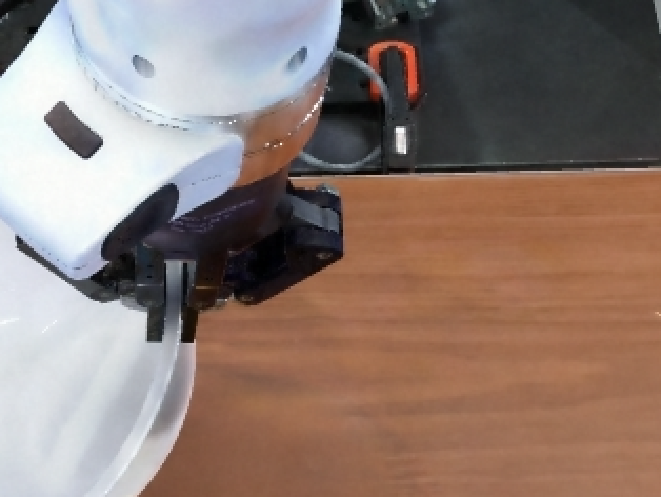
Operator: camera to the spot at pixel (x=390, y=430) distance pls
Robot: Around 89.2 centimetres.
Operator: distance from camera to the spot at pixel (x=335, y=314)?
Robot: Around 92.4 centimetres.
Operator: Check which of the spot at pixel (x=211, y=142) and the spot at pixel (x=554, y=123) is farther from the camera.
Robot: The spot at pixel (x=554, y=123).
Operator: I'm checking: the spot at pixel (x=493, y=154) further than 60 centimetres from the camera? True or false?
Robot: True.
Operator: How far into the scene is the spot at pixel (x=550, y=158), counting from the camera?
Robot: Around 103.4 centimetres.
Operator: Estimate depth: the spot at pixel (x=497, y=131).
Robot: Around 104.2 centimetres.
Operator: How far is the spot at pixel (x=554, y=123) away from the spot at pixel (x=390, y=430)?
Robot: Around 25.5 centimetres.
